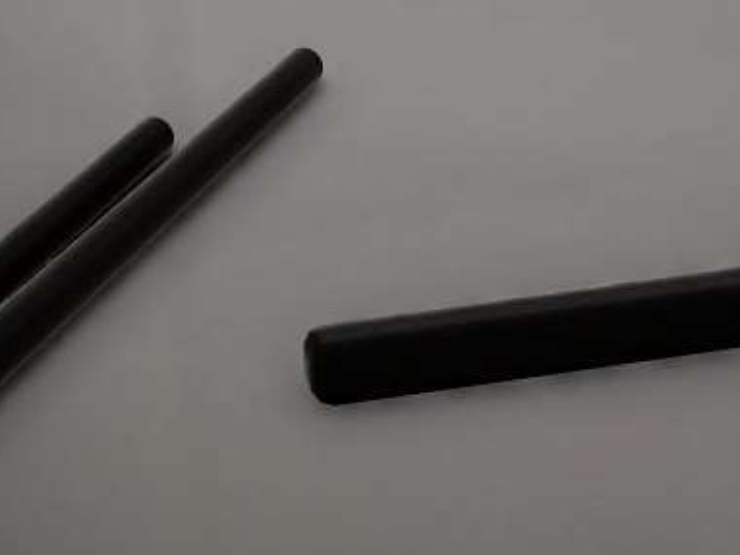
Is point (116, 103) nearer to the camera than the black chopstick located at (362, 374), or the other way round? The black chopstick located at (362, 374) is in front.
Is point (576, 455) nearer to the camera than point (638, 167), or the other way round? Point (576, 455) is in front.
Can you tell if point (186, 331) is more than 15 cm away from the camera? Yes.
